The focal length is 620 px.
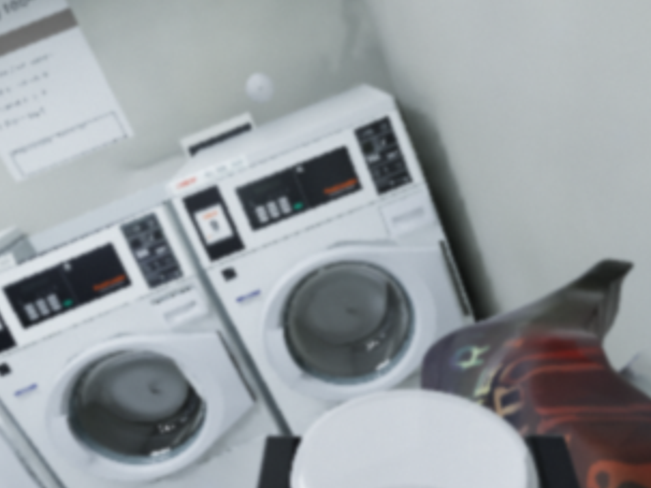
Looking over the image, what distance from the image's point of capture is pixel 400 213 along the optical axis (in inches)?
69.65

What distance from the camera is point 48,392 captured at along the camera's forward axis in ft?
6.152

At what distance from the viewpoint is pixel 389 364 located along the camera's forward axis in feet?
6.199

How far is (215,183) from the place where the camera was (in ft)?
5.845

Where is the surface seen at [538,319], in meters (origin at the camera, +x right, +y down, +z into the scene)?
(0.136, 0.048, 0.380)

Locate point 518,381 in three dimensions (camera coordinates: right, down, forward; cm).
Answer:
(10.2, 7.3, 31.2)

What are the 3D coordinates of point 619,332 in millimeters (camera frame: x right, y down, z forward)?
(476, 142, 946)

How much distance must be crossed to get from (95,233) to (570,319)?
1620 mm

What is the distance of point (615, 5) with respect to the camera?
25.06 inches

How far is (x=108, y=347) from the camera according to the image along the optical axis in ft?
5.908

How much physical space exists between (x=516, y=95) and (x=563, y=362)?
812 millimetres

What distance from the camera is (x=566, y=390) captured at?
11.38 inches

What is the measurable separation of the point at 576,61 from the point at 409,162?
3.256ft

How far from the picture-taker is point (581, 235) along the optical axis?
96.7 centimetres

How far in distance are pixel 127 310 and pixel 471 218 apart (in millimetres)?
1036

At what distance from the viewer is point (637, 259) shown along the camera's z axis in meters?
0.790
